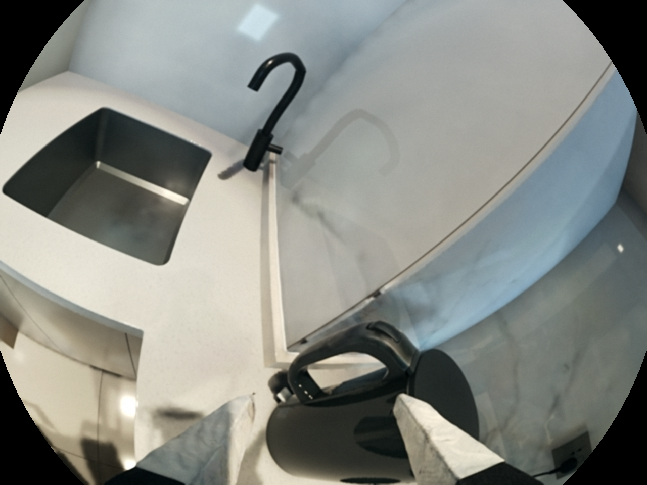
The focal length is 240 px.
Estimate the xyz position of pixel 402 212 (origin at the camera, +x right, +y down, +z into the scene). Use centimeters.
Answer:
(7.9, -3.0, 22.7)

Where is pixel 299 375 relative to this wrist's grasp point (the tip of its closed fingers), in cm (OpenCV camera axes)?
(-2.6, 8.1, 15.2)

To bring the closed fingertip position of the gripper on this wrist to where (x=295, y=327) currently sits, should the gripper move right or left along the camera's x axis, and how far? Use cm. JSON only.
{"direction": "left", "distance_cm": 3.7}

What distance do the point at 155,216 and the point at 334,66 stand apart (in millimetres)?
677

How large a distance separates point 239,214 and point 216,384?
0.34 meters

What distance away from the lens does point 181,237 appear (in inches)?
13.74

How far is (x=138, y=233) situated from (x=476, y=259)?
0.69 m

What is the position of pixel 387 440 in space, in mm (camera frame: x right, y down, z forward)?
(47, 146, 125)

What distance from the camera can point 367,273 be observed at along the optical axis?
0.24 meters

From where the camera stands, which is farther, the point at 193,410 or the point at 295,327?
the point at 295,327

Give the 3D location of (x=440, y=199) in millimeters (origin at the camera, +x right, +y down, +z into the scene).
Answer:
(107, -39, 194)

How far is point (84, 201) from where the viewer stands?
1.274 ft

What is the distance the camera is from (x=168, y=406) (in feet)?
0.60

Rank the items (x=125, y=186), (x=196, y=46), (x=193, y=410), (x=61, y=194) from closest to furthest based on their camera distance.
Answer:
(x=193, y=410), (x=61, y=194), (x=196, y=46), (x=125, y=186)

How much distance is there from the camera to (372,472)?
0.12 metres

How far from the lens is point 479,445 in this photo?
0.04m

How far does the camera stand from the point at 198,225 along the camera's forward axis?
15.37 inches

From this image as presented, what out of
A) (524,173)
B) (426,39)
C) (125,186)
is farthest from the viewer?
(125,186)

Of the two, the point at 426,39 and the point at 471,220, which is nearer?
the point at 471,220

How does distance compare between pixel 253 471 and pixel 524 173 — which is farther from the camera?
pixel 253 471

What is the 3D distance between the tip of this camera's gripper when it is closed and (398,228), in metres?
0.18

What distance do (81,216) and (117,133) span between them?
252 millimetres

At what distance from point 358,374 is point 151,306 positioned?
14.84 inches

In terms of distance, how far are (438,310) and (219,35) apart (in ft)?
2.68

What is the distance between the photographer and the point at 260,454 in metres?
0.21

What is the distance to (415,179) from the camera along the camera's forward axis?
0.23 m

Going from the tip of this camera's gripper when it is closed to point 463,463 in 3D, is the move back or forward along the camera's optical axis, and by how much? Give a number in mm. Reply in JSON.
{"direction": "back", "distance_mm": 49}
